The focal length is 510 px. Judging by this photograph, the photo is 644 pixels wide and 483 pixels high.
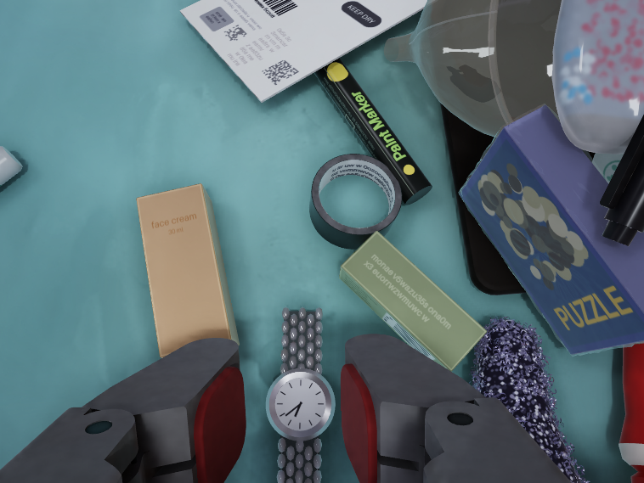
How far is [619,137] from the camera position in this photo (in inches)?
5.86

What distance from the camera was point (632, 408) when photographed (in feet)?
0.634

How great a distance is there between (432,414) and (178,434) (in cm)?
6.5

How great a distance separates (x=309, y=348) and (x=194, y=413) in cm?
7.4

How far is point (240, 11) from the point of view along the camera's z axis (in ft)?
0.802

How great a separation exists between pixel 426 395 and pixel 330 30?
0.170m

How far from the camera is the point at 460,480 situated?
0.324 ft

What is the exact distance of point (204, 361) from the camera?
0.158 meters

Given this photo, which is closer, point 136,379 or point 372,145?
point 136,379

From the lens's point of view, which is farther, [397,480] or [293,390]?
[293,390]

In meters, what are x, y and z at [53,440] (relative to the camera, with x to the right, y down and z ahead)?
(-0.060, 0.045, 0.115)

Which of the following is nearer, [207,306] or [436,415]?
[436,415]

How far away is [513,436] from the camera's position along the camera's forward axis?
0.368 feet

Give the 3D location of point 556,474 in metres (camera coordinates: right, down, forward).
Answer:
(0.046, 0.045, 0.100)

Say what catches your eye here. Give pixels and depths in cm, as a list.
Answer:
- green carton [377,272]: 20.1 cm
- black marker [343,91]: 23.3 cm
- silver wristwatch [302,399]: 19.9 cm
- dark ring [393,189]: 22.1 cm
- light orange carton [180,238]: 20.7 cm

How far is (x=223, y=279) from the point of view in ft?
0.687

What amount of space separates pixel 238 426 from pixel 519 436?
0.282 ft

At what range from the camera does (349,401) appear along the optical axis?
15.4 cm
